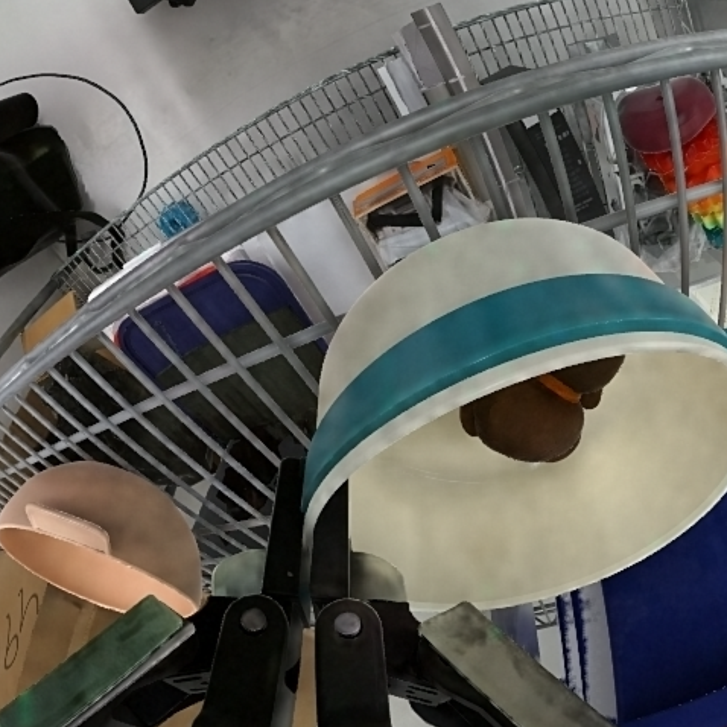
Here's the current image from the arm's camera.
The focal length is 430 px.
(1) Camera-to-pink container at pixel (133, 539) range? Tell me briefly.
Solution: The depth is 6.2 inches.
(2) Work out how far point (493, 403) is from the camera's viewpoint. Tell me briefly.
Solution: About 4.3 inches.
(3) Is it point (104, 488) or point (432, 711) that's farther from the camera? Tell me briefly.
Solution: Point (104, 488) is further away.
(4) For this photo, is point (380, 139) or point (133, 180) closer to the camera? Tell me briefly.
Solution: Point (380, 139), by the look of it.
